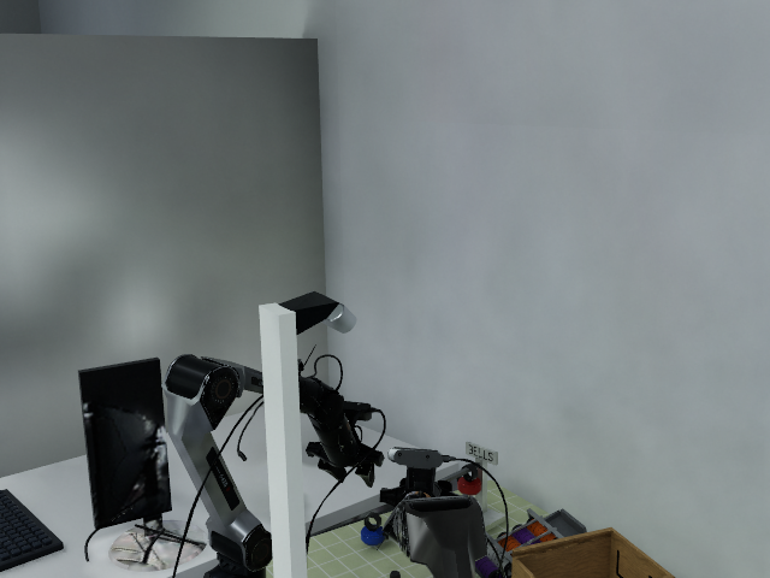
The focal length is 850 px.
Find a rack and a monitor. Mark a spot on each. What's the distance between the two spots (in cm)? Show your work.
Rack: at (568, 525), depth ≈ 150.3 cm
Monitor: at (134, 402), depth ≈ 154.2 cm
Gap across the image ≈ 80.3 cm
Depth gap = 154.2 − 150.3 = 3.9 cm
Straight-line distance = √(gap across the image² + depth gap²) = √(80.3² + 3.9²) = 80.4 cm
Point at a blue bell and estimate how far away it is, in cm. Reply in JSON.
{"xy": [372, 534], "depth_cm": 156.2}
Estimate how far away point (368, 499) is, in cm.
176.9
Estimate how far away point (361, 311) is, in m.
2.21
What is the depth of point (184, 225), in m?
2.12
